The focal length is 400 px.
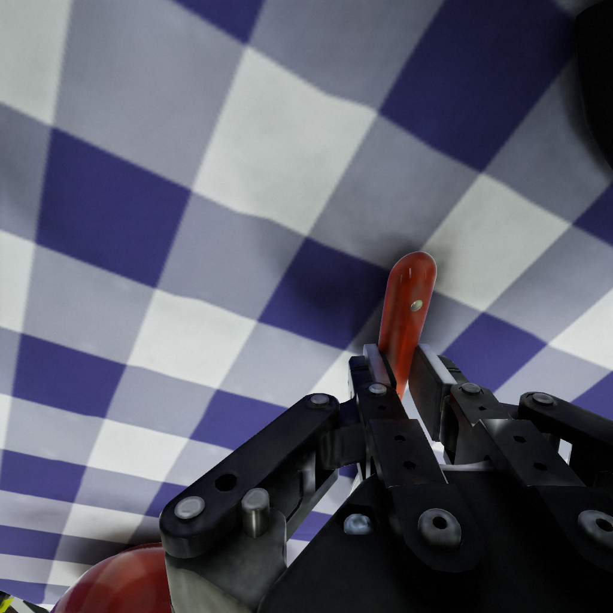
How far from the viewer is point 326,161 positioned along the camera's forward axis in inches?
4.94

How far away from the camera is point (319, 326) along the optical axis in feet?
0.544

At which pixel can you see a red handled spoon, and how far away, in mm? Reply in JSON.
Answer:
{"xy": [398, 308], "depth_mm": 139}

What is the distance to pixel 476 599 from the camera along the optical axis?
6.2cm

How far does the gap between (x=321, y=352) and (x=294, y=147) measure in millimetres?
87

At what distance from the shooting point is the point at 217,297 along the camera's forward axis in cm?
15.5

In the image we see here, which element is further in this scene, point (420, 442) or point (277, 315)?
point (277, 315)

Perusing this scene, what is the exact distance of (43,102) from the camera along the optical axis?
0.112 m

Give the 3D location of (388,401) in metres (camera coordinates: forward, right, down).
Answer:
(0.116, 0.024, 0.027)

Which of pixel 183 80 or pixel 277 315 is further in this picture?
pixel 277 315

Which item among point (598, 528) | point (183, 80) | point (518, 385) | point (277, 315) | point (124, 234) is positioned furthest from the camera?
point (518, 385)

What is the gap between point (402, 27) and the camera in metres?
0.105

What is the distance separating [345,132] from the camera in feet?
0.396

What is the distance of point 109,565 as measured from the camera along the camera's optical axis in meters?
0.251

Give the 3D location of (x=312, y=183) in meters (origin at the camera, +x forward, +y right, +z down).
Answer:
(0.130, 0.002, -0.040)

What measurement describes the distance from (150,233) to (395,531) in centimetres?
11.6

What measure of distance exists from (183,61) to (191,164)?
0.091 feet

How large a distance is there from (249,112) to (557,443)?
0.417ft
